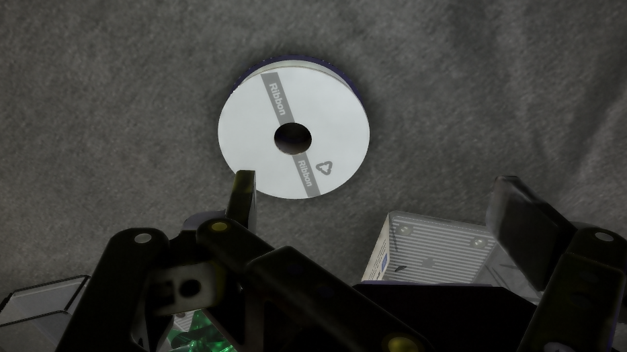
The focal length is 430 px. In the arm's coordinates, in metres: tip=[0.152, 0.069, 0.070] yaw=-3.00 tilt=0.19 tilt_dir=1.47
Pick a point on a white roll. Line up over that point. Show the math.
White roll: at (317, 89)
Going straight down, the gripper lands at: (356, 109)
Offset right in the image ≈ -0.021 m
Offset up in the image ≈ 0.011 m
Image right, in the arm's axes = (cos(yaw), sin(yaw)) = (cos(-3.00), sin(-3.00)) = (-0.990, -0.141)
Image up, in the arm's axes = (-sin(yaw), cos(yaw)) = (0.141, -0.990)
Move = offset right × image right + offset up × image up = -0.021 × (-0.990, -0.141) + 0.011 × (0.141, -0.990) = (0.022, -0.008) m
Target = tip + move = (0.152, 0.069) + (0.022, -0.008) = (0.174, 0.061) m
Distance to move = √(0.022² + (-0.008)²) = 0.023 m
Lined up before the move (within 0.02 m)? 0.023 ≥ 0.02, so no
